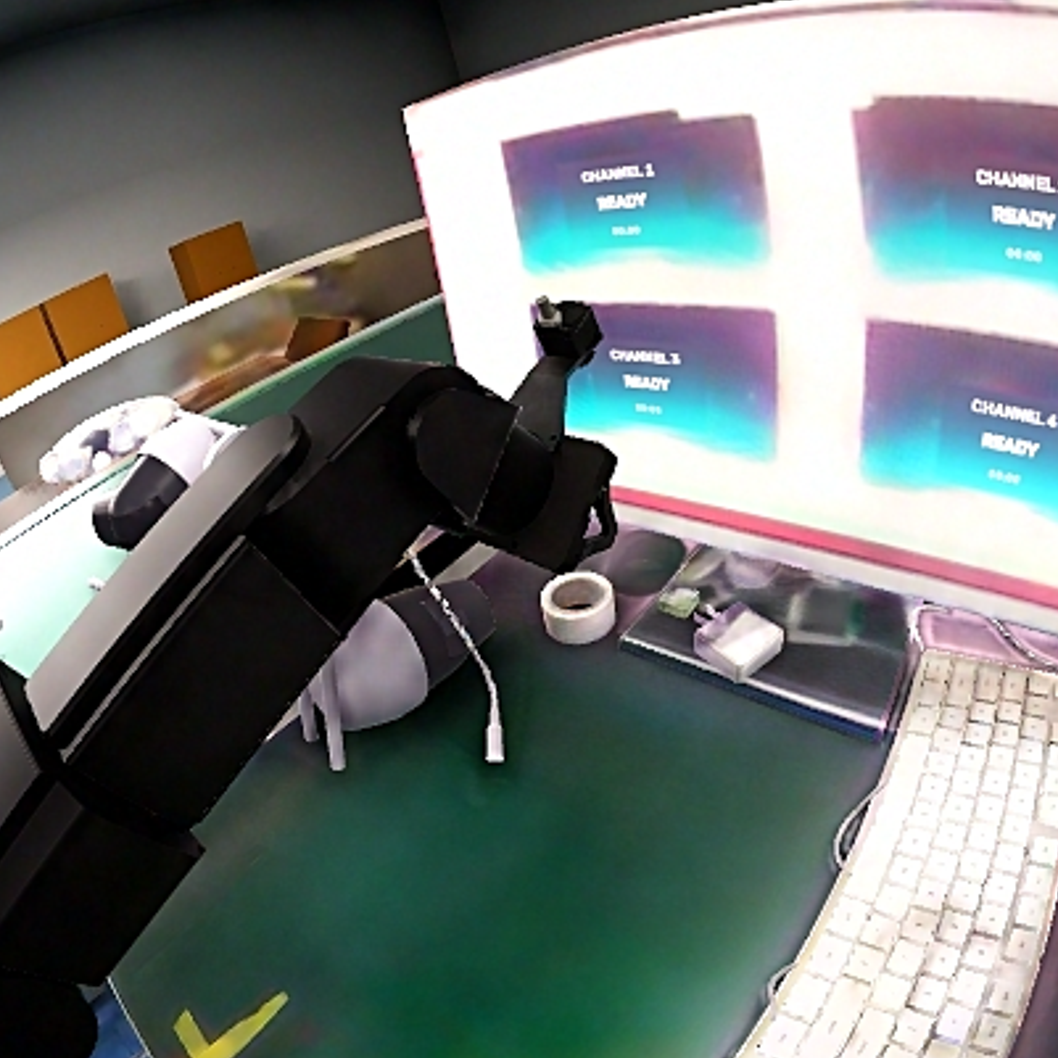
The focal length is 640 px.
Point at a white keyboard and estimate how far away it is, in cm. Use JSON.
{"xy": [890, 953], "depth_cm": 20.2}
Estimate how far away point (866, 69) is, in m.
0.196
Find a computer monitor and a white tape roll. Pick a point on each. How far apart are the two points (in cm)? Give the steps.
Computer monitor: at (930, 352), depth ≈ 24.5 cm
White tape roll: at (587, 629), depth ≈ 45.7 cm
Gap across the image ≈ 21.3 cm
Depth gap = 45.7 − 24.5 = 21.2 cm
Straight-line distance = √(gap across the image² + depth gap²) = √(21.3² + 21.2²) = 30.1 cm
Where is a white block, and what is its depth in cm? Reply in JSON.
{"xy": [740, 629], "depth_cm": 39.7}
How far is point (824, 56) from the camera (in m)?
0.207
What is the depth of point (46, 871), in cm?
15.3
